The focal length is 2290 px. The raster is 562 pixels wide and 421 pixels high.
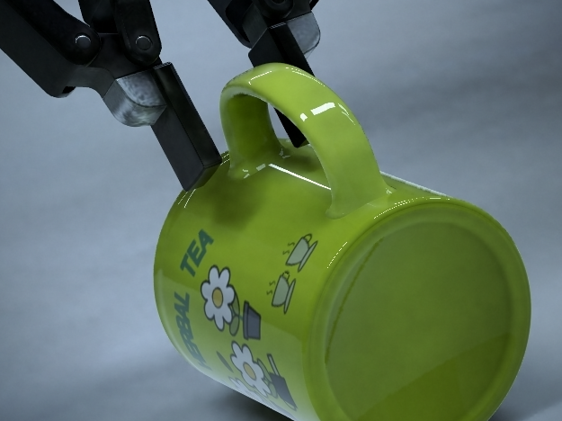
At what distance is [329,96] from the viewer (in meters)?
0.692

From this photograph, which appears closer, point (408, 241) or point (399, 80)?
point (408, 241)

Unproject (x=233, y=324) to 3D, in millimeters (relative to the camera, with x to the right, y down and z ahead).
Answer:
(-15, 35, 709)

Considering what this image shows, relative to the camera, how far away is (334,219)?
2.251 ft

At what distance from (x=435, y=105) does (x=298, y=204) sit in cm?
36.1

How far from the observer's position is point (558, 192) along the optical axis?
915 millimetres

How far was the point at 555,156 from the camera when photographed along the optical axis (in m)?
0.957

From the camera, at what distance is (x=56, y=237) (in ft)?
3.194

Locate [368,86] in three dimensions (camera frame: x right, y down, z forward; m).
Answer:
(0.042, -0.060, 1.104)

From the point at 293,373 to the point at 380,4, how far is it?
593 mm

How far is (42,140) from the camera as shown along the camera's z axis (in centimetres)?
111.7

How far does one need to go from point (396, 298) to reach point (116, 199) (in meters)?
0.339

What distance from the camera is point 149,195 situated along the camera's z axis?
3.298 feet

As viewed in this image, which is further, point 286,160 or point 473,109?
point 473,109

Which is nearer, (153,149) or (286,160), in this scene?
(286,160)

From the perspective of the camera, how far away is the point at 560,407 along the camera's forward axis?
2.384 feet

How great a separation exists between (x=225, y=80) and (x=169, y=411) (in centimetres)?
40.5

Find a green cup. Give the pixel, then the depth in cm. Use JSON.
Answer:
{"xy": [344, 258], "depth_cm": 67.3}
